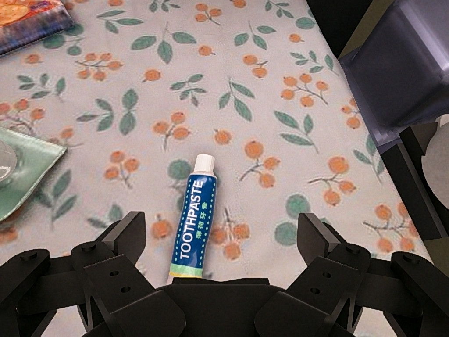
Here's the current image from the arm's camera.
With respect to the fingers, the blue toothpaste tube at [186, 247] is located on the left.
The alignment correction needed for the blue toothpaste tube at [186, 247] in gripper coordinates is 4.0 cm left and 8.2 cm down.
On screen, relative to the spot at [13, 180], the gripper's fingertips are lower.
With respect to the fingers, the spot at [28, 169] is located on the left.
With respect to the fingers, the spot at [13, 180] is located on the left.
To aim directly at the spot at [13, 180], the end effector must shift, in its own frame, down.
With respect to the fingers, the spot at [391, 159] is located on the right.
